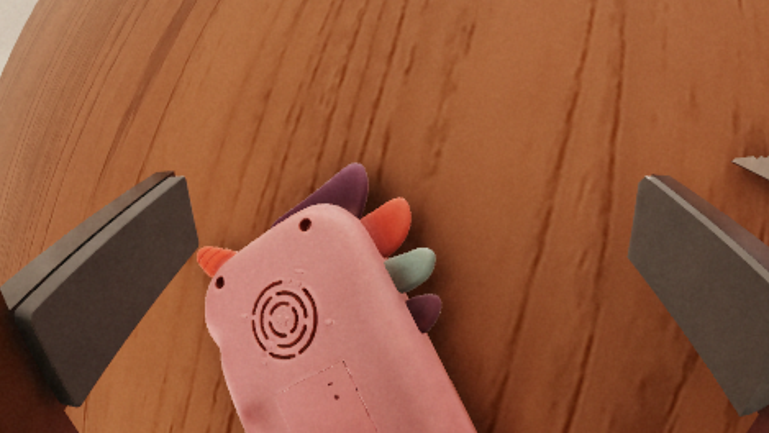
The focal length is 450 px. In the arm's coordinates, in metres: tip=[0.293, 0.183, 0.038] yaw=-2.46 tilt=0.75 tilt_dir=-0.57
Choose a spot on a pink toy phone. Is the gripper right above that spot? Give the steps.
Pink toy phone: at (302, 299)
Where the gripper would land: (475, 270)
Offset right in the image ~ -0.047 m
Offset up in the image ~ -0.010 m
Image right, in the arm's axes = (cos(yaw), sin(yaw)) = (cos(-2.46), sin(-2.46)) = (-0.777, -0.630)
Image up, in the arm's axes = (-sin(yaw), cos(yaw)) = (0.630, -0.777)
Move = offset right * image right + offset up * image up = -0.047 * (-0.777, -0.630) + (-0.010) * (0.630, -0.777) = (0.030, 0.037) m
Goal = tip + move = (0.293, 0.183) + (0.030, 0.037) = (0.323, 0.220) m
Length of the move = sqrt(0.030**2 + 0.037**2) = 0.048 m
Lined up (within 0.02 m)? 0.048 >= 0.02, so no
